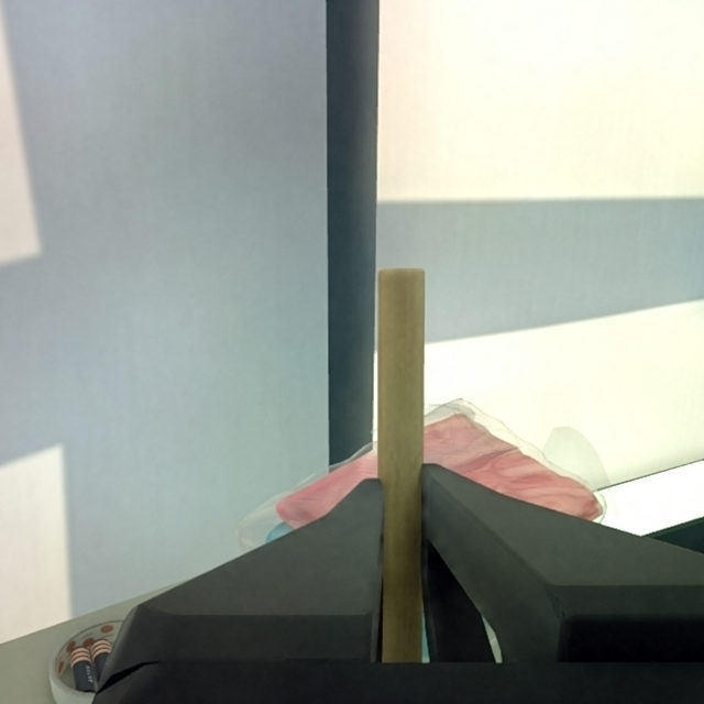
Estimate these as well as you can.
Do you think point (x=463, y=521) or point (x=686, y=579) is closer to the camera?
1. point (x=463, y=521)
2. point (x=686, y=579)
2

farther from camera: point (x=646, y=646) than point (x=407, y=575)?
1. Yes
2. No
2

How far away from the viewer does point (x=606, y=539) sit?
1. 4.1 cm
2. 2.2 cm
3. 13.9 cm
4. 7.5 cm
4

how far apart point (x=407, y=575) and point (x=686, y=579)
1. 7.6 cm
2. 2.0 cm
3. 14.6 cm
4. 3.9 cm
1

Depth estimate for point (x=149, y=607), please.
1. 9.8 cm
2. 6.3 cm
2

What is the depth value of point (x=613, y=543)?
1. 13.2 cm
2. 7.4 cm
2

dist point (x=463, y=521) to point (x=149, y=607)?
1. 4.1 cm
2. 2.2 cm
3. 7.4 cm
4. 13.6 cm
1

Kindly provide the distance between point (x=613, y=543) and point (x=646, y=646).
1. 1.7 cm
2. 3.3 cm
1

